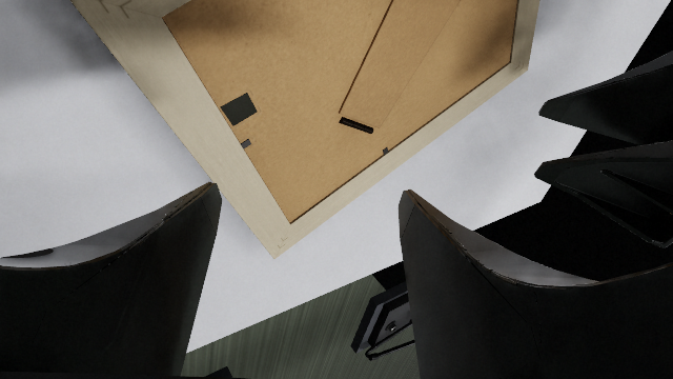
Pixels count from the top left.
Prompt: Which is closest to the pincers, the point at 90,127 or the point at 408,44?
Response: the point at 90,127

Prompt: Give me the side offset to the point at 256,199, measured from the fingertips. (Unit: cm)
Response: left: 3.8 cm

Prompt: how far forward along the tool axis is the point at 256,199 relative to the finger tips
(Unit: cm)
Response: 4.7 cm

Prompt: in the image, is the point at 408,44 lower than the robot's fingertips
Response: no

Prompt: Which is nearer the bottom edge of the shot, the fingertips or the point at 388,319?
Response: the point at 388,319

